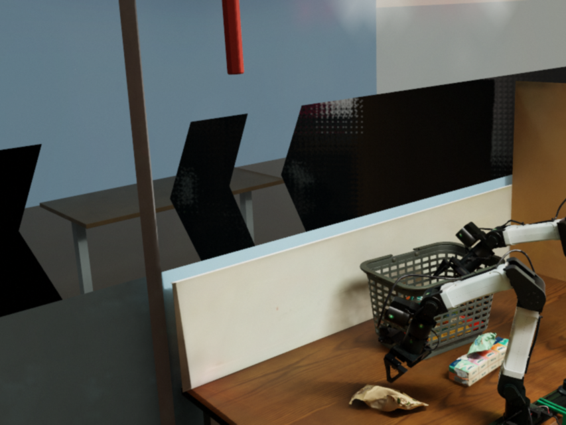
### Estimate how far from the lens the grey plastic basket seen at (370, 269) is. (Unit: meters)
about 2.37 m

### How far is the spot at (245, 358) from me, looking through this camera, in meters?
about 2.32 m

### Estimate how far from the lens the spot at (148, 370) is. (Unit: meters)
about 2.16 m

